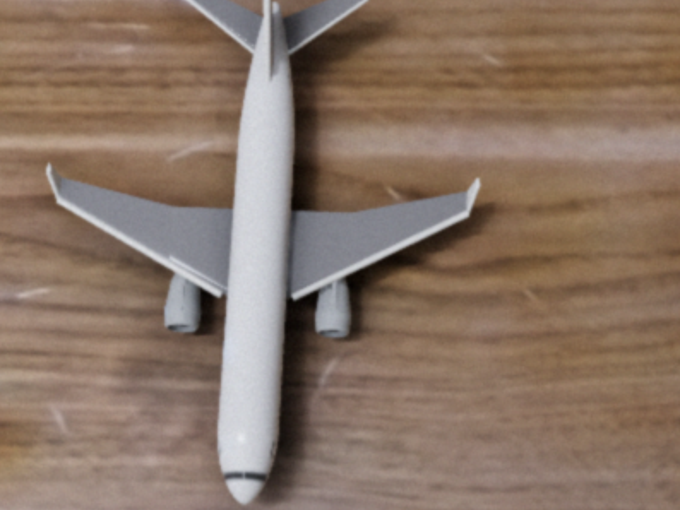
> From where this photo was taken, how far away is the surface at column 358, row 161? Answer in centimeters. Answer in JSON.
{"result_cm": 33.8}
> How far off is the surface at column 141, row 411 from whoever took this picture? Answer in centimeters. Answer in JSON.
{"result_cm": 31.4}
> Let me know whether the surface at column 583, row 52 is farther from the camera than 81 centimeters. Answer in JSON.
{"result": false}
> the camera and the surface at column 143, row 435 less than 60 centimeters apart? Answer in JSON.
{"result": true}
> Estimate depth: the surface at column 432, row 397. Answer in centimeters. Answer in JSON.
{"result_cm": 31.5}
